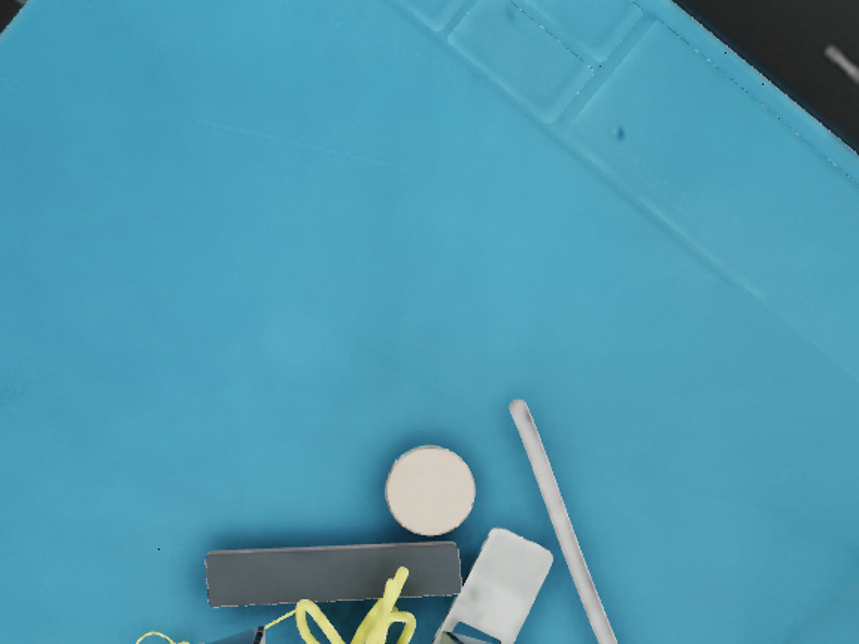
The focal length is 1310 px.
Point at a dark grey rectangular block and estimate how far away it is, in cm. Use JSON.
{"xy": [263, 565], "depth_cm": 25.4}
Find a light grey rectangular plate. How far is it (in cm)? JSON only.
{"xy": [521, 564], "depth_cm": 25.5}
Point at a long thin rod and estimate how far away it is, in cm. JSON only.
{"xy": [527, 428], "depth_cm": 25.4}
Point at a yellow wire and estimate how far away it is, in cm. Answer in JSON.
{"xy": [376, 625], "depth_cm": 25.0}
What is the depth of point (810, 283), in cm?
25.6
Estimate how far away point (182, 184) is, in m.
0.257
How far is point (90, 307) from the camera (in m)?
0.258
